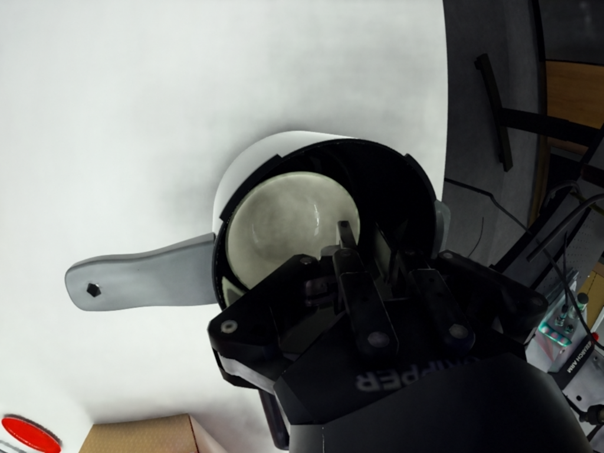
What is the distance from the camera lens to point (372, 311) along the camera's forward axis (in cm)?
8.4

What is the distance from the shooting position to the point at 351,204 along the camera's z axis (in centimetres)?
16.7

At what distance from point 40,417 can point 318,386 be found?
16.41 inches

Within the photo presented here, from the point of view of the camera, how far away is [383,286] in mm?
171

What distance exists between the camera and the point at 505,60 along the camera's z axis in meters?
1.084

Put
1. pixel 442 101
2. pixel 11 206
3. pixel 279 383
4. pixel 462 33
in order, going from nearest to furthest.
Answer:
pixel 279 383, pixel 11 206, pixel 442 101, pixel 462 33

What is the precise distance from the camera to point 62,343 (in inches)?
6.98

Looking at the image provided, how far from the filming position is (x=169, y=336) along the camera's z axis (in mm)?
208

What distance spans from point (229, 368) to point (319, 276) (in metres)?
0.054

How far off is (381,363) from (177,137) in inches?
6.28

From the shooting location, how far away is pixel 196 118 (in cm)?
15.6

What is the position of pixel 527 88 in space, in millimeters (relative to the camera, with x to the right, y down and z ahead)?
(1352, -828, 1204)

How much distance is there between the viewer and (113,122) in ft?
0.457

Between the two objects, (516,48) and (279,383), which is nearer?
(279,383)

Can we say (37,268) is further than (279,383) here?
Yes

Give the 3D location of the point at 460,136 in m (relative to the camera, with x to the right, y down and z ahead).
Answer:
(0.749, -0.425, 1.166)

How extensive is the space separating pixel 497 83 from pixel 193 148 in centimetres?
161.1

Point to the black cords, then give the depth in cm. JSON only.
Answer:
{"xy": [567, 182], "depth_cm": 32.9}
